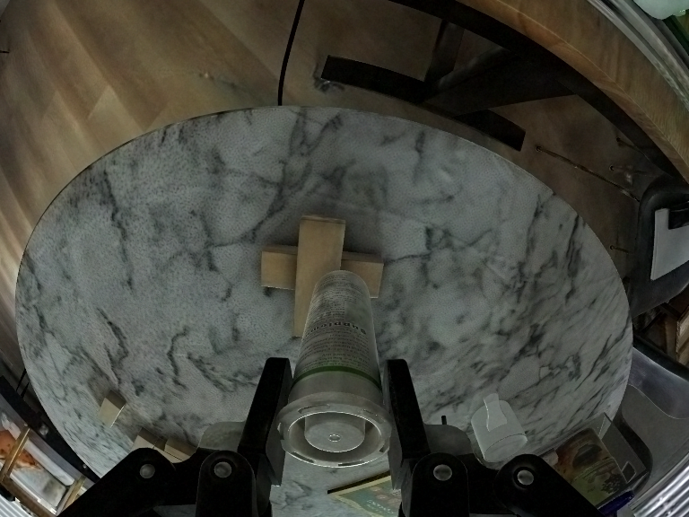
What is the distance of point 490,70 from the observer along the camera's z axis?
0.323 metres

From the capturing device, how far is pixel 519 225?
7.32 inches

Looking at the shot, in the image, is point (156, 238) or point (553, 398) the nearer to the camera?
point (156, 238)

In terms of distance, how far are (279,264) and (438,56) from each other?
32.20 inches

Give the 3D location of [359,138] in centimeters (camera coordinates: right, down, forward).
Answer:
(0.9, -7.1, 16.8)

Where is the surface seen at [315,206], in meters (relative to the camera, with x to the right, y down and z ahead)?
(-0.018, -0.032, 0.183)

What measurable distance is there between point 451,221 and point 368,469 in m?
0.295

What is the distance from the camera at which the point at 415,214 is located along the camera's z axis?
0.184 meters

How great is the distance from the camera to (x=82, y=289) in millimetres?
206

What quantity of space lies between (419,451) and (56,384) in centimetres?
51.4

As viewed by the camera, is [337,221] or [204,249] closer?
[337,221]

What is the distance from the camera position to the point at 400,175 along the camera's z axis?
0.176m

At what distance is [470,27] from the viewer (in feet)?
0.719

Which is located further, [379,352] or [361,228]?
[379,352]

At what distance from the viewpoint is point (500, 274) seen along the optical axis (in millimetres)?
199

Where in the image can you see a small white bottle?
[336, 360]

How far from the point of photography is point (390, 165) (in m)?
0.173

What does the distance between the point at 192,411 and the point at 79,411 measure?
0.258m
